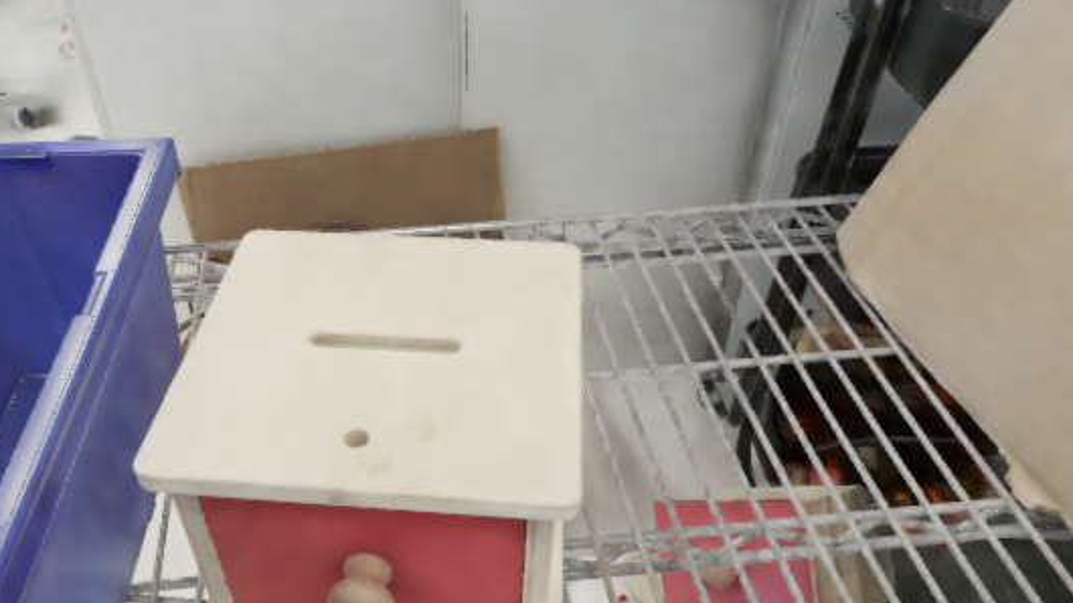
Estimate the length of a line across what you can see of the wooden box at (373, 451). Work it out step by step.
Real span ≈ 14.9 cm
Edge pixels: (144, 441), (580, 461)
Span in pixels = sqrt((580 - 144)^2 + (461 - 441)^2) = 436 px
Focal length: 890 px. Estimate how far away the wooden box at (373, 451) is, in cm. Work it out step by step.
Distance from the camera = focal length * real span / span in pixels = 890 * 14.9 / 436 = 30.4 cm
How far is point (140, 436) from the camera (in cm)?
39.4
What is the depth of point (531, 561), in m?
0.32
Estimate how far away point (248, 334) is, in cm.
34.6
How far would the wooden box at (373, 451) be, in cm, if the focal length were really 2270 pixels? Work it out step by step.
Distance from the camera = focal length * real span / span in pixels = 2270 * 14.9 / 436 = 77.6 cm
